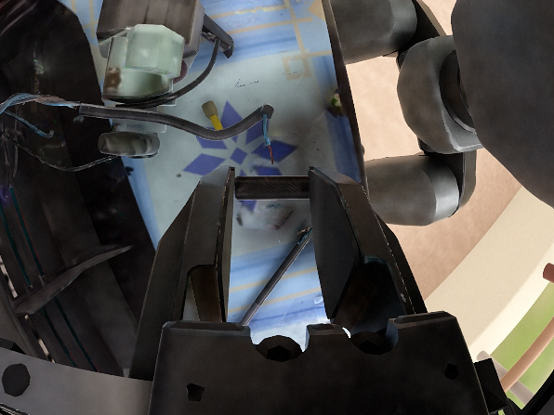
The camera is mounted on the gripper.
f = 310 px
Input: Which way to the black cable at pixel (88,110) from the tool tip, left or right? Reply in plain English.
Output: To grasp the black cable at pixel (88,110), the jaws have to slide left.
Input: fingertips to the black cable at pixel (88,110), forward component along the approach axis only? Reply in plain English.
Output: Moving straight along its axis, the tool tip reaches the level of the black cable at pixel (88,110) after 4.9 cm.
